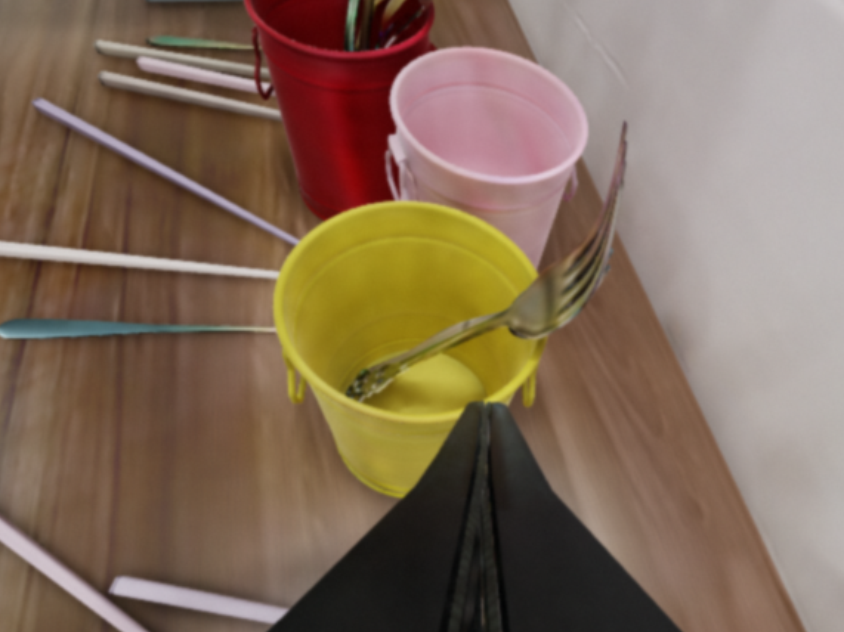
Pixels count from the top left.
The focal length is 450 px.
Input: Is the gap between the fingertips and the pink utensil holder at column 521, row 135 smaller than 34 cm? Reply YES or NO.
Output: YES
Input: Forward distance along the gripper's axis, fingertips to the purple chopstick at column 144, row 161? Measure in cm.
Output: 25 cm ahead.
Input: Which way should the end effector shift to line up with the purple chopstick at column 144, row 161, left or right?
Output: left
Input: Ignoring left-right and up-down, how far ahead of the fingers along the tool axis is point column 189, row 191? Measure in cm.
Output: Around 24 cm to go.
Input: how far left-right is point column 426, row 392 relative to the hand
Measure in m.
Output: From here, 0.03 m left.
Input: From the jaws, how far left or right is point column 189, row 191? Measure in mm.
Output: Best guess: 198 mm left.
